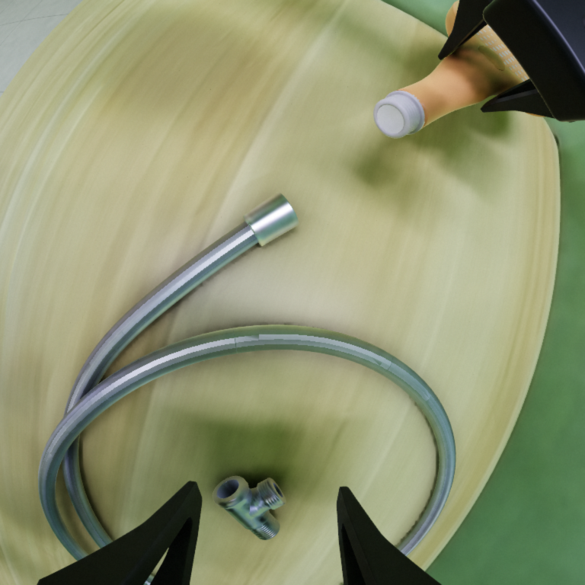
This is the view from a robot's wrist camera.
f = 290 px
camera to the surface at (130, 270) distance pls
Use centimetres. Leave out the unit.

16.2

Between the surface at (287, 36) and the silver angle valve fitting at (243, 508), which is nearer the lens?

silver angle valve fitting at (243, 508)

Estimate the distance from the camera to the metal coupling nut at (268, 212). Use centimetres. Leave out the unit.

15.3

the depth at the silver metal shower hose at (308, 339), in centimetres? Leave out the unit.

16.4

